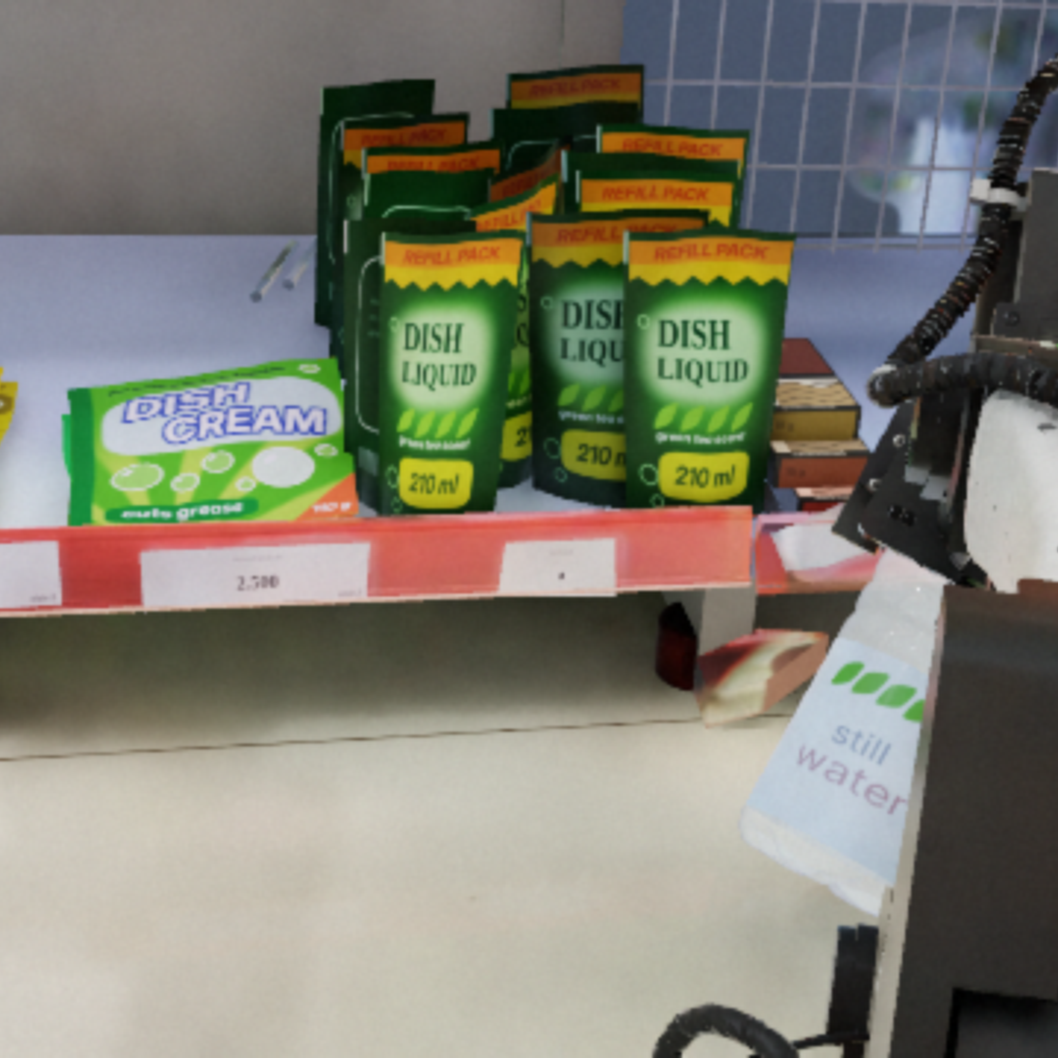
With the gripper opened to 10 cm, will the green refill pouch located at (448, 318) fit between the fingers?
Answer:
Yes.
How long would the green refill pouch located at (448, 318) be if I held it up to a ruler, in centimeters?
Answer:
13.5 cm.
